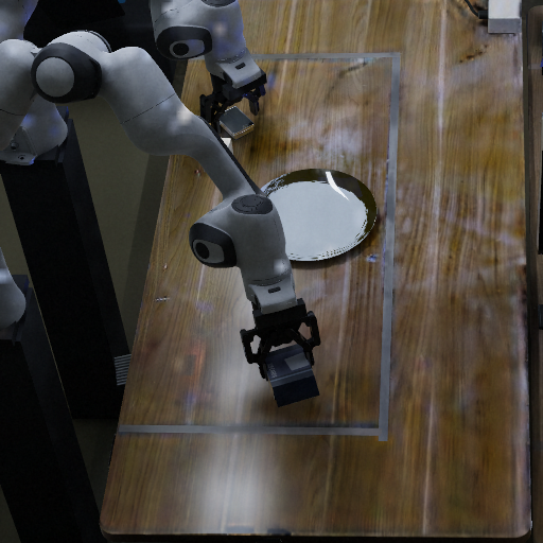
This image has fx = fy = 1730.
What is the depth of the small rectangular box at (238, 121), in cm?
372.6
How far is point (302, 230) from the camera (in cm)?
342.3
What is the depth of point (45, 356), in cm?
348.2
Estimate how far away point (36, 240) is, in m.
3.822
